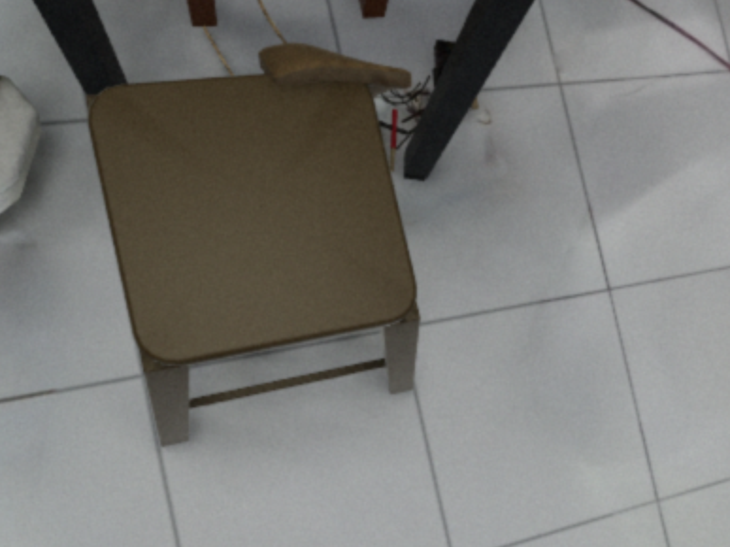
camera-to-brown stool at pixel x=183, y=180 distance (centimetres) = 66.2
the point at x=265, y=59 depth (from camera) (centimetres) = 71.4
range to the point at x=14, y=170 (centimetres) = 98.4
